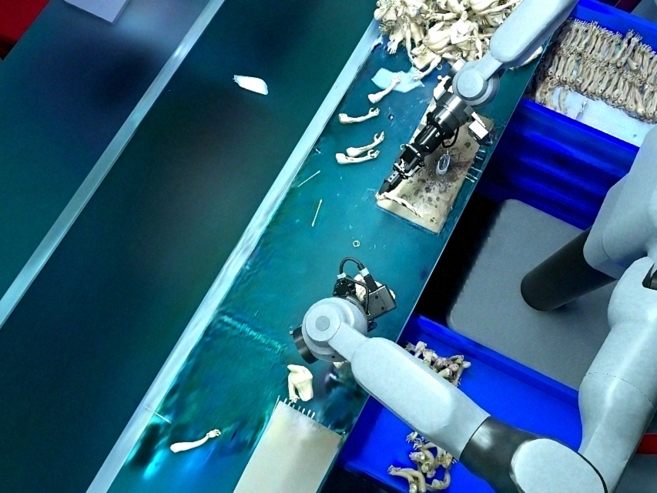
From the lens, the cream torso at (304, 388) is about 1.15 m away.
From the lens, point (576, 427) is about 1.28 m away.
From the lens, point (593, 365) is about 0.70 m away.
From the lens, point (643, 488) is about 1.71 m away.
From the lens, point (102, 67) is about 1.42 m away.
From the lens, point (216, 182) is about 1.32 m away.
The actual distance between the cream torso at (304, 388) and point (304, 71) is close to 0.79 m.
